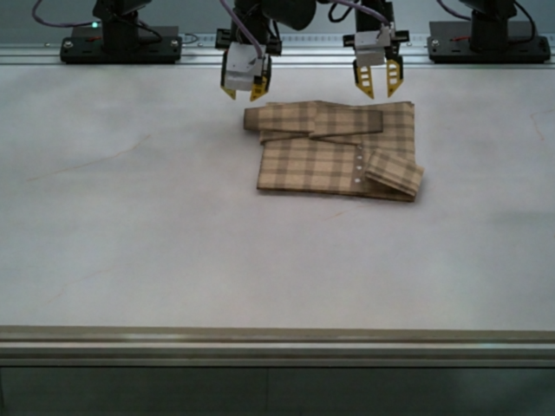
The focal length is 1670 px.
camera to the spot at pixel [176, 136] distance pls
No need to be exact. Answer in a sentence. It's roughly 2.5 m from the lens.
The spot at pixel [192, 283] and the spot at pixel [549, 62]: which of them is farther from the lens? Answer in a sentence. The spot at pixel [549, 62] is further.
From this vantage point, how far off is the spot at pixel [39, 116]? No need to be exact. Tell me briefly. Depth: 2.6 m.
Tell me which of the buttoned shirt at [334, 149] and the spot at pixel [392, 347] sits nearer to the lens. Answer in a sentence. That's the spot at pixel [392, 347].
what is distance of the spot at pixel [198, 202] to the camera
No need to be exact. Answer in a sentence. The spot at pixel [198, 202] sits about 2.4 m away.
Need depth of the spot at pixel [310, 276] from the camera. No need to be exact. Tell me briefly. 2.2 m or so.
